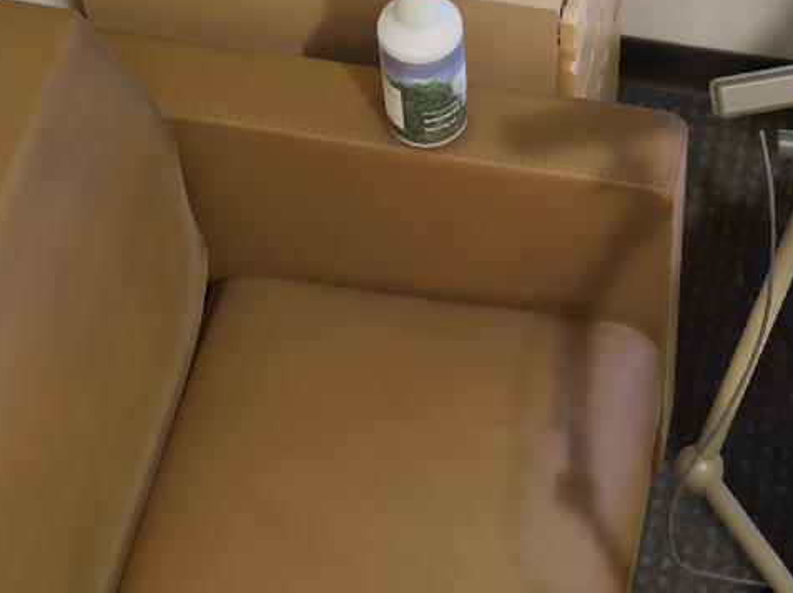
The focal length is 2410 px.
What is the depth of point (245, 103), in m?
2.560
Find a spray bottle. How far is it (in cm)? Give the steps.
Pixel: (434, 34)
Endpoints: (381, 63), (463, 54)
Apparent span = sqrt((463 - 381)**2 + (63 - 54)**2) = 82 px
Real span ~ 8.4 cm
Depth = focal length * real span / apparent span = 2410 * 8.4 / 82 = 246.9 cm
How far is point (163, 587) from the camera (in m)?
2.511
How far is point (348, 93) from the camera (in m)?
2.566
